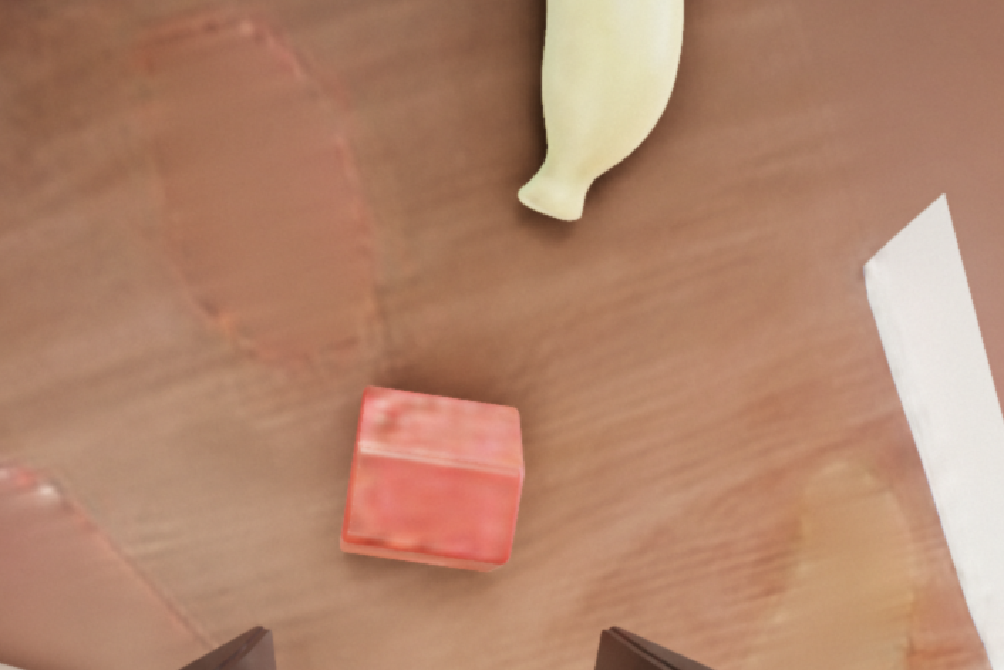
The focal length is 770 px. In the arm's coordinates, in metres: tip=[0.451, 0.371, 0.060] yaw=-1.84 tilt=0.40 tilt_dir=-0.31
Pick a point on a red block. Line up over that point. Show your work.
Red block: at (411, 450)
Spot straight below the gripper: (423, 531)
Gap right in the image ≈ -0.003 m
Gap up in the image ≈ 0.018 m
Image right, in the arm's axes = (cos(yaw), sin(yaw)) = (cos(-1.84), sin(-1.84)) = (-0.266, -0.964)
Image up, in the arm's axes = (-sin(yaw), cos(yaw)) = (0.964, -0.266)
Move = gap right × image right + gap up × image up = -0.003 × (-0.266, -0.964) + 0.018 × (0.964, -0.266) = (0.018, -0.002) m
New position = tip + move = (0.451, 0.371) + (0.018, -0.002) = (0.469, 0.369) m
Distance to move = √(0.018² + (-0.002)²) = 0.018 m
Lined up already (within 0.02 m)? 0.018 < 0.02, so yes
